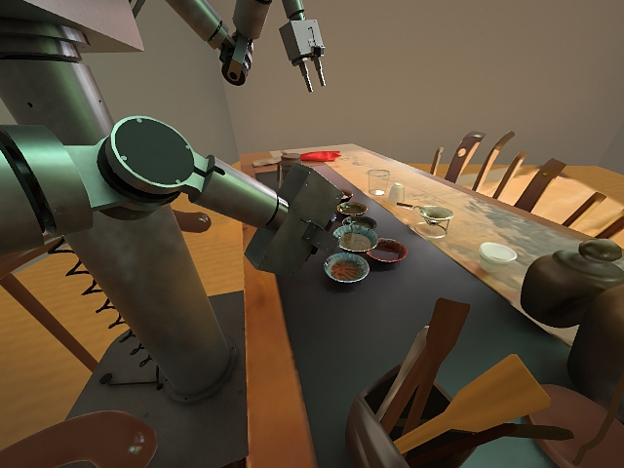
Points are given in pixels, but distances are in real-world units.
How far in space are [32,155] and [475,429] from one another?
327mm

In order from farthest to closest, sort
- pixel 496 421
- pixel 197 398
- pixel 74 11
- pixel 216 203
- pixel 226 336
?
pixel 226 336 → pixel 197 398 → pixel 74 11 → pixel 216 203 → pixel 496 421

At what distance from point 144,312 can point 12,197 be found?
0.37 m

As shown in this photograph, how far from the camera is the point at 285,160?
761mm

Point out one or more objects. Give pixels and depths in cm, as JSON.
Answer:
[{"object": "clear glass cup", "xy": [381, 178], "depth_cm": 73.1}, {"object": "dark olive-brown utensil", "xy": [544, 431], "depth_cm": 11.5}, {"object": "turquoise tea cup", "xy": [354, 234], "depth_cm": 44.9}, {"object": "dark red container", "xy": [389, 254], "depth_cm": 46.8}, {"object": "reddish-brown wooden utensil", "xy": [448, 325], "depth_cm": 16.3}, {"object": "yellow-orange utensil", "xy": [511, 395], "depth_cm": 13.3}]

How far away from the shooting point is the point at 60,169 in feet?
0.48

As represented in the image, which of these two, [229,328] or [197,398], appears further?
[229,328]

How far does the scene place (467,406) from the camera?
0.15 metres

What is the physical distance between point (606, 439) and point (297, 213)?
1.239ft

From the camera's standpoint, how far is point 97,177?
18.7 centimetres

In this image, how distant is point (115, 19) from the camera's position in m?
0.34

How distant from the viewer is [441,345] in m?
0.17

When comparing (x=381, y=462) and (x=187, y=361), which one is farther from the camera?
(x=187, y=361)

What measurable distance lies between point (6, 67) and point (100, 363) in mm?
777

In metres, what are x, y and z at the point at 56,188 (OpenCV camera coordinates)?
(-0.166, -0.029, 0.147)

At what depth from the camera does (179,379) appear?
0.55 m

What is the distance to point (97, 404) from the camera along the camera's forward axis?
58.8 cm

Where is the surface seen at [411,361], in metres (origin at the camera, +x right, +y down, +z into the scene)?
(0.080, 0.101, 0.180)
